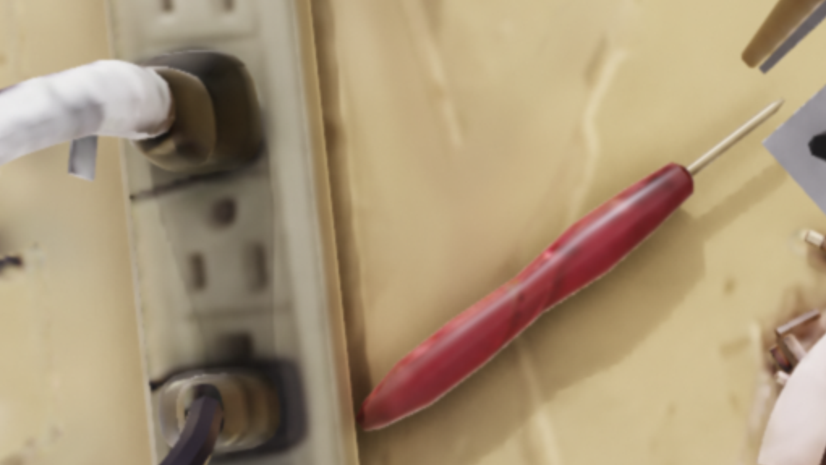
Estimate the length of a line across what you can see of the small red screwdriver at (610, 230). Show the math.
Real span ≈ 14.2 cm
Edges: (361, 427), (780, 98)
Span in pixels = √((780 − 361)² + (427 − 98)²) = 533 px
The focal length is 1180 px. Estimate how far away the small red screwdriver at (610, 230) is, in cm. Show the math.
Depth = focal length × real span / span in pixels = 1180 × 14.2 / 533 = 31.4 cm
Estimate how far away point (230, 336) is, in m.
0.268
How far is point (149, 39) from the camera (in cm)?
26.7
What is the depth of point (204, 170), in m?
0.265
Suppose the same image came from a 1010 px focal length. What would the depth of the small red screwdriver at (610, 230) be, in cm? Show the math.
Depth = focal length × real span / span in pixels = 1010 × 14.2 / 533 = 26.9 cm
